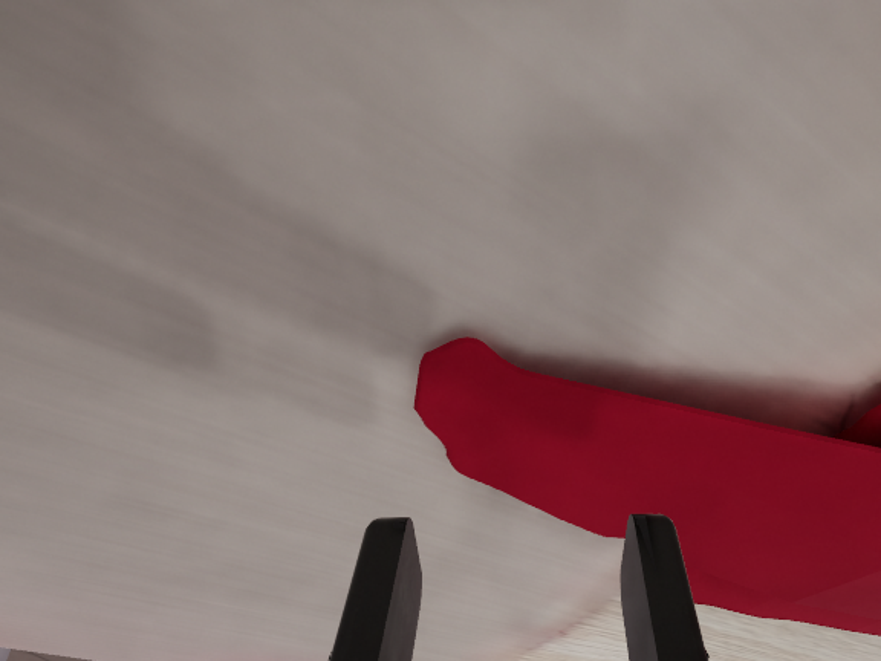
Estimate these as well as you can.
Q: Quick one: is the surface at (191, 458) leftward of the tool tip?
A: yep
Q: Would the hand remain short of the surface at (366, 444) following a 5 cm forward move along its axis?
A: nope
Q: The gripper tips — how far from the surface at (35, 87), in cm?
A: approximately 9.5 cm
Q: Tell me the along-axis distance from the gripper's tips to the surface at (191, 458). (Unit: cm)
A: approximately 2.9 cm
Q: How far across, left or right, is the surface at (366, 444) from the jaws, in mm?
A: left by 34 mm
